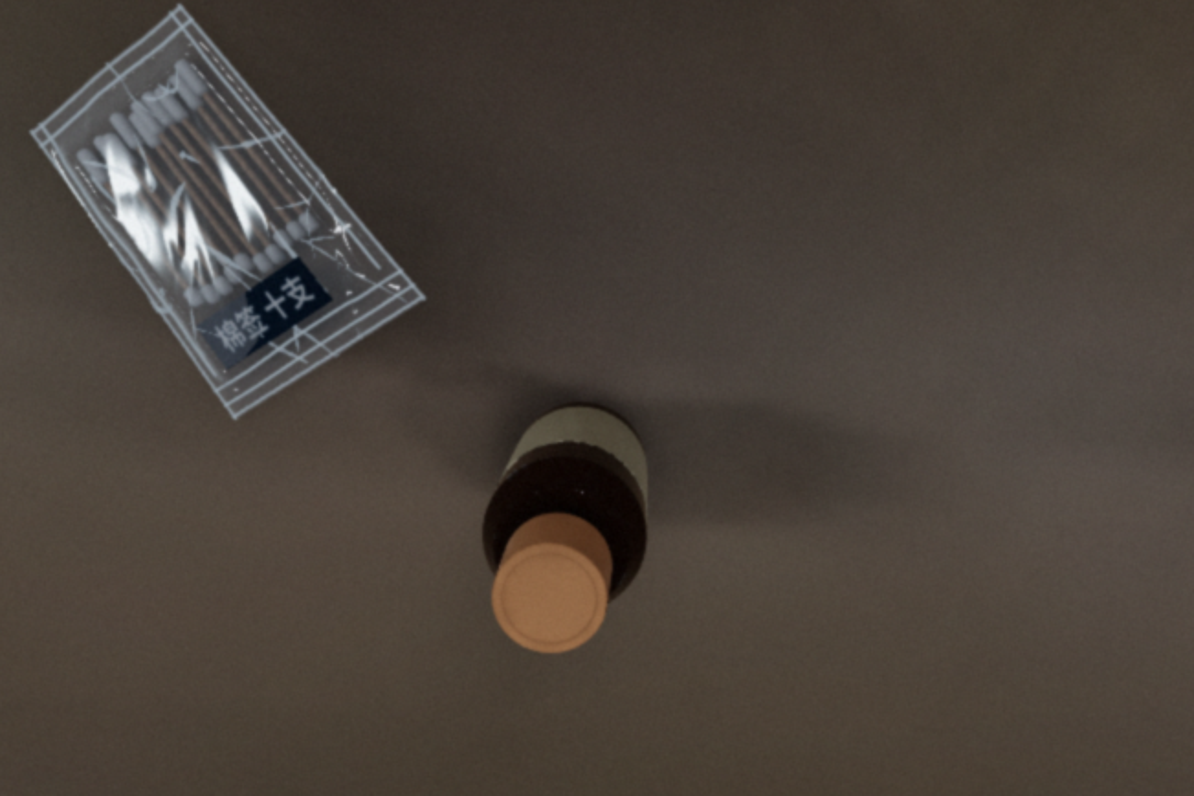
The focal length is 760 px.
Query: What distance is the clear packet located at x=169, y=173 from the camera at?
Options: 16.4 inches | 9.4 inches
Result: 9.4 inches
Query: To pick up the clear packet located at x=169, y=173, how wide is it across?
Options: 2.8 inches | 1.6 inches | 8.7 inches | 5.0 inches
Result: 2.8 inches
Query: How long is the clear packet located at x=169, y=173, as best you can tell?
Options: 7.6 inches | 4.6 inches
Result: 4.6 inches
